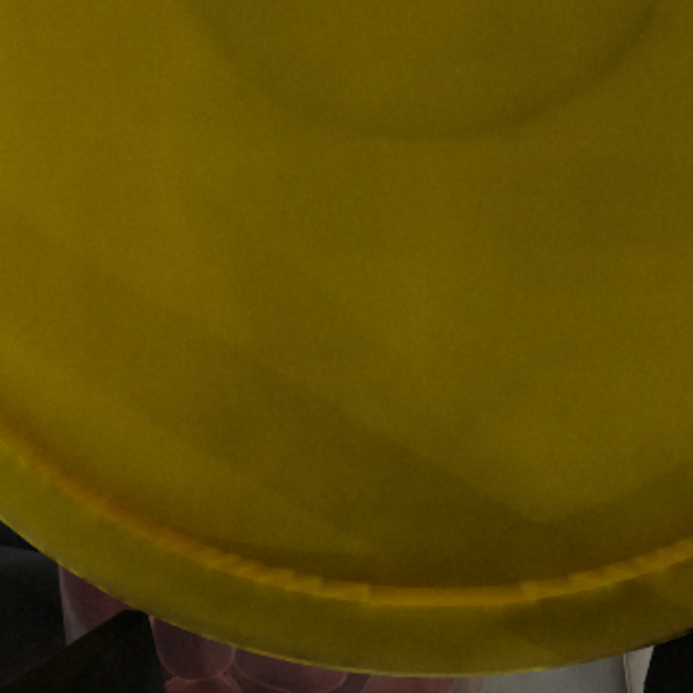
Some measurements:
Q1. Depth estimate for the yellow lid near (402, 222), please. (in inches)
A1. approx. 3.1 inches

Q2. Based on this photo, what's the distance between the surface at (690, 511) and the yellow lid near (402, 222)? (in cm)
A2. approx. 4.2 centimetres

